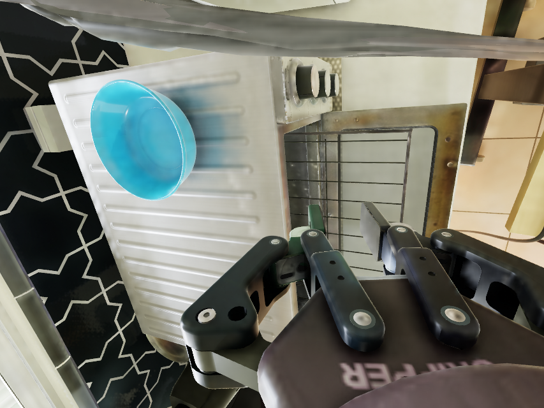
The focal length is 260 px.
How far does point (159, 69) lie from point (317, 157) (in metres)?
0.249

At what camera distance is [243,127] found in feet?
0.833

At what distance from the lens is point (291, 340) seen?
0.074 m

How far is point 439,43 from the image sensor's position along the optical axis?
0.050 meters

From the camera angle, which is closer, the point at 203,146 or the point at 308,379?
the point at 308,379

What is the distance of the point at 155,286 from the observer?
16.23 inches

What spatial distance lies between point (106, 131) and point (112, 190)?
10.5cm

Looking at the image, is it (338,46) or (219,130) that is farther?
(219,130)

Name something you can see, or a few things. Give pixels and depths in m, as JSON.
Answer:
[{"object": "blue bowl", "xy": [142, 154], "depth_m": 0.310}]

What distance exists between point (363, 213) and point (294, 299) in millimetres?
202

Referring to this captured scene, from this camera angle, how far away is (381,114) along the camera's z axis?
36.3cm

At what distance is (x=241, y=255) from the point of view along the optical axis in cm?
31.9

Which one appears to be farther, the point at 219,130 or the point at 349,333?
the point at 219,130

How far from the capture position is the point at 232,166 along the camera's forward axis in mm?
275

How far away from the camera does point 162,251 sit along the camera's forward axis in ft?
1.222

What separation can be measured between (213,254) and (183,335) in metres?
0.260

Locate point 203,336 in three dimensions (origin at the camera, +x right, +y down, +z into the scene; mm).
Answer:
(-20, 39, 78)

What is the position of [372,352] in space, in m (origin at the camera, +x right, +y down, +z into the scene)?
(0.027, 0.040, 0.068)
